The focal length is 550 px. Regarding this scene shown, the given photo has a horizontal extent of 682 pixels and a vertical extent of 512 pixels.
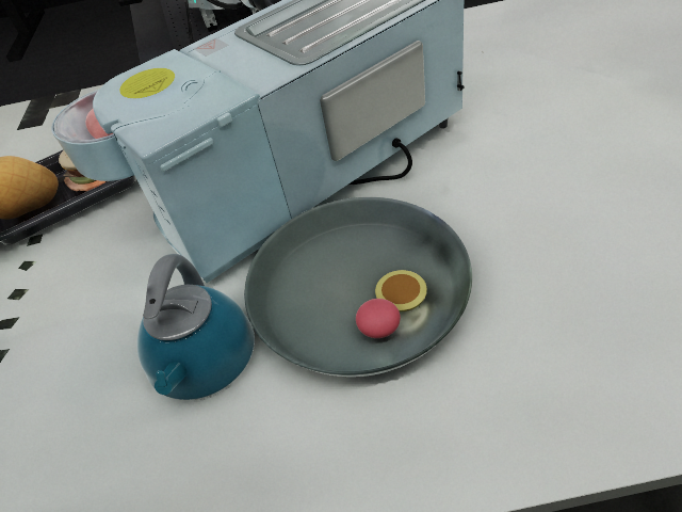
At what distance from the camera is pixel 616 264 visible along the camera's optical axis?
0.618 m

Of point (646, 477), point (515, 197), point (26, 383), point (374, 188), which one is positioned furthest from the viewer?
point (374, 188)

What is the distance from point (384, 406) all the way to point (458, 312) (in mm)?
125

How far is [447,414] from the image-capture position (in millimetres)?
527

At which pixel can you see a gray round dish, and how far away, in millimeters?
[304, 291], 651 millimeters

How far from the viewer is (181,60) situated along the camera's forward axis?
2.127 ft

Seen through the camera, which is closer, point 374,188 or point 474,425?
point 474,425

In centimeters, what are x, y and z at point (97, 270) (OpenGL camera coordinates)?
(-32.2, -1.9, -72.9)

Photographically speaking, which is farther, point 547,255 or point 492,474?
point 547,255

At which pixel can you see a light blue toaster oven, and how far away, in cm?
(206, 112), 56.1 cm

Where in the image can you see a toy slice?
(398, 283)

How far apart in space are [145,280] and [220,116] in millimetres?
260

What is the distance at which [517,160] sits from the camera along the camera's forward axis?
760 mm

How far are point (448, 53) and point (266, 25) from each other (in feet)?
0.782

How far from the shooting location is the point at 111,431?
56.5cm

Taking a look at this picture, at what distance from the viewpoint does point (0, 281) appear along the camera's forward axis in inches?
29.20

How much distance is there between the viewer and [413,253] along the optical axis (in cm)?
66.8

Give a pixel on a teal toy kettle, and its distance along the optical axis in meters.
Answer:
[179,361], 0.544 meters

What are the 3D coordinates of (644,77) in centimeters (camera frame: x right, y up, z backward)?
(46.6, 27.5, -84.9)

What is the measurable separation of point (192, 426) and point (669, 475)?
436 millimetres

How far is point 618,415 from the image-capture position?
0.503m
